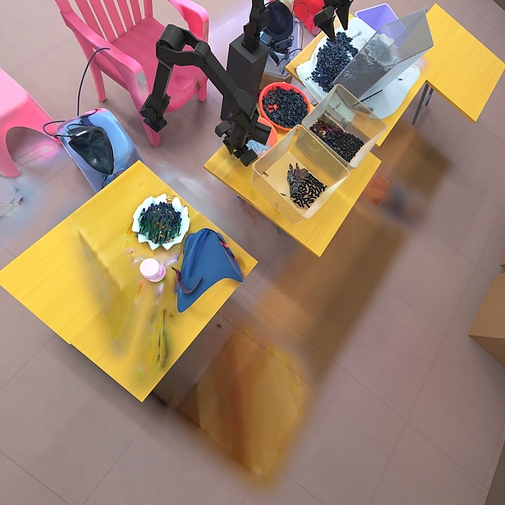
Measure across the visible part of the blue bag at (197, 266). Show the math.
Real size: about 21.1 cm
Edge pixels: (177, 277), (230, 250)
Size in the image = sqrt((230 - 177)^2 + (277 - 250)^2) = 59 px
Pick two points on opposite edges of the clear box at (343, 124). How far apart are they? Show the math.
Real size: about 28.8 cm
Edge pixels: (319, 101), (370, 149)
Size in the image = sqrt((370 - 319)^2 + (149 - 101)^2) = 70 px
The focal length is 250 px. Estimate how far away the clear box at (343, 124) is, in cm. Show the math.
Depth = focal length * real size / size in the image = 250 * 28.8 / 70 = 102.9 cm
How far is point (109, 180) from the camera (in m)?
1.20
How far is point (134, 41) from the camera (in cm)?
125.3
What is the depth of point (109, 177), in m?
1.19
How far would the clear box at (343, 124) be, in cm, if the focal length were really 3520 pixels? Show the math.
Depth = focal length * real size / size in the image = 3520 * 28.8 / 70 = 1448.2 cm
